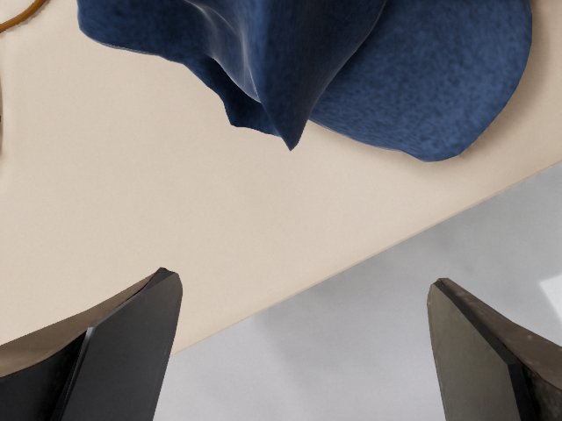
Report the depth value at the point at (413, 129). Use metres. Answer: The picture puts the point at (413, 129) at a depth of 0.245 m.
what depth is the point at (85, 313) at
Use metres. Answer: From the lens, the point at (85, 313) is about 0.109 m away.
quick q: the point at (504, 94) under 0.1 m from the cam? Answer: No.
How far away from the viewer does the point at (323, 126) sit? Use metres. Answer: The range from the camera to the point at (323, 126) is 0.286 m.
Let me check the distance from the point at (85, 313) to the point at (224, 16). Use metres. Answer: The point at (85, 313) and the point at (224, 16) are 0.124 m apart.
